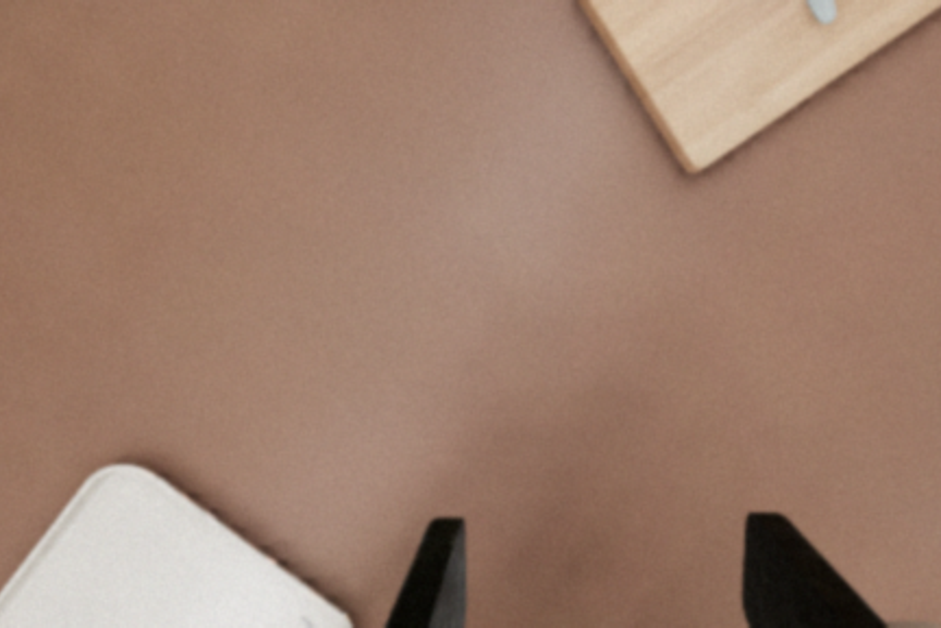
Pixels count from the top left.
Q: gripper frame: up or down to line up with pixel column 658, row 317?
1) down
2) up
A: 2)
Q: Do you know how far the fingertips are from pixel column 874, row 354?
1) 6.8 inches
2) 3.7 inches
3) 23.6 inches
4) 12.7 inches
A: 4)
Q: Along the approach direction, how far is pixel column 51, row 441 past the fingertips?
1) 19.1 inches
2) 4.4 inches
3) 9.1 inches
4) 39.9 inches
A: 3)
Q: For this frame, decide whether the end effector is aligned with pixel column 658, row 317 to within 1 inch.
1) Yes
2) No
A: 2)
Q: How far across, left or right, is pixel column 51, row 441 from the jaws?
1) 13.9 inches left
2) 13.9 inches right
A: 1)
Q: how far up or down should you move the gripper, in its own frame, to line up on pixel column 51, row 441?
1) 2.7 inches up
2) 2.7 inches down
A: 2)
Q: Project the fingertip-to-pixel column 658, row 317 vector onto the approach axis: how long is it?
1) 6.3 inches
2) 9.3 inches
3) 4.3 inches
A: 2)
